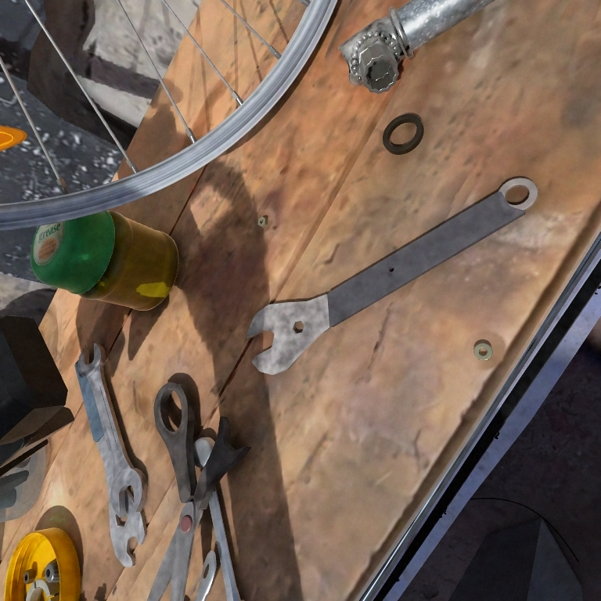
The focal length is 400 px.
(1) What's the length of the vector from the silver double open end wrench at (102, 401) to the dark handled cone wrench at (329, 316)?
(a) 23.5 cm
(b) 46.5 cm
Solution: (a) 23.5 cm
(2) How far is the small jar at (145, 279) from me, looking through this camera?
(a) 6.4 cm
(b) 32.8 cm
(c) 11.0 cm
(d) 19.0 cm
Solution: (b) 32.8 cm
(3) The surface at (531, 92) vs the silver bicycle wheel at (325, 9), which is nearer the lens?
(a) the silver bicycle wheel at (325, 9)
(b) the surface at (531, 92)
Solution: (b) the surface at (531, 92)
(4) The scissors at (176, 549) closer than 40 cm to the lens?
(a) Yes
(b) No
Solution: (a) Yes
